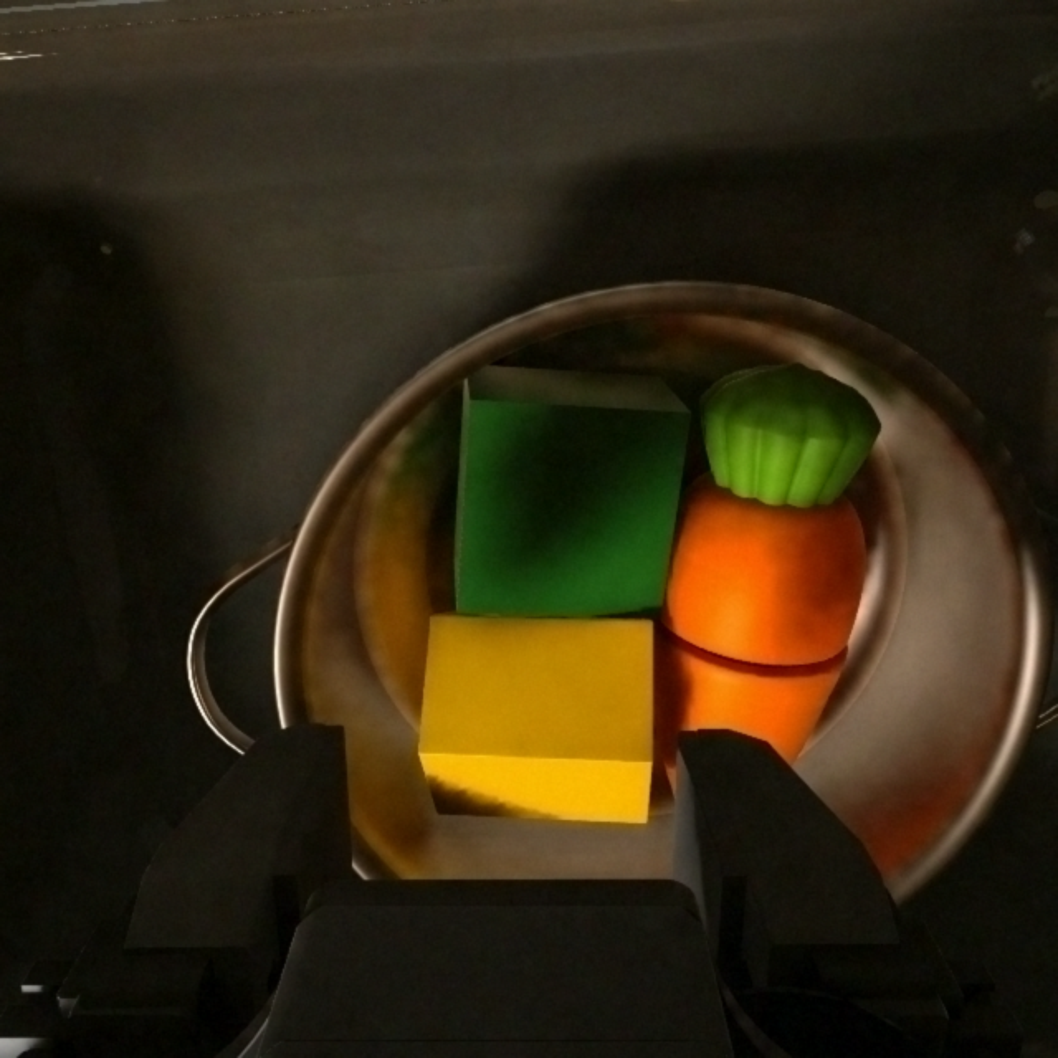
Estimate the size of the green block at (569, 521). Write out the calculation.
Physical size ≈ 4.4 cm
Endpoints: (564, 616), (578, 372)
Size in the image = √((578 − 564)² + (616 − 372)²) = 244 px
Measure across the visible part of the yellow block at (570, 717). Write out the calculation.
Physical size ≈ 4.0 cm
Endpoints: (421, 711), (652, 721)
Size in the image = √((652 − 421)² + (721 − 711)²) = 231 px
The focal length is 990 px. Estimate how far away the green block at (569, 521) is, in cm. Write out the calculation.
Depth = focal length × physical size / size in the image = 990 × 4.4 / 244 = 17.9 cm
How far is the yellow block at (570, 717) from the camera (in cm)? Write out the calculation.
Depth = focal length × physical size / size in the image = 990 × 4.0 / 231 = 17.1 cm
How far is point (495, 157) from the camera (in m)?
0.161
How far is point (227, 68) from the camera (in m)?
0.118
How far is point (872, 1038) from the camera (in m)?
0.084
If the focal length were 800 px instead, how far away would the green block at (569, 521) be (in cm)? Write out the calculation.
Depth = focal length × physical size / size in the image = 800 × 4.4 / 244 = 14.4 cm
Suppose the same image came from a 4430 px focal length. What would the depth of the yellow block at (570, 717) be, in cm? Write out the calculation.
Depth = focal length × physical size / size in the image = 4430 × 4.0 / 231 = 76.7 cm
